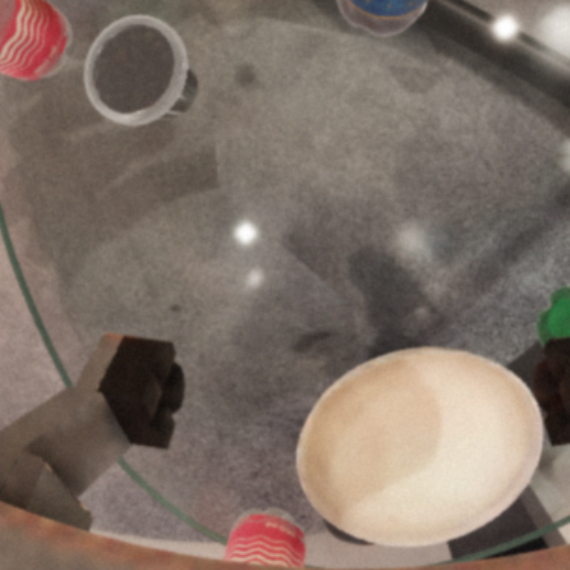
larger camera distance the point at x=560, y=414 or the point at x=443, y=468 = The point at x=443, y=468
the point at x=532, y=438 / the cream plate at pixel x=437, y=481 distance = 3in
depth order the point at x=403, y=14 vs the cream plate at pixel x=437, y=481 - farther = The cream plate at pixel x=437, y=481
straight-line distance the point at x=403, y=14 to the point at x=560, y=414 = 10in
the point at x=476, y=503 range from camera = 15in
further back: the point at x=160, y=446 or the point at x=509, y=379 = The point at x=509, y=379
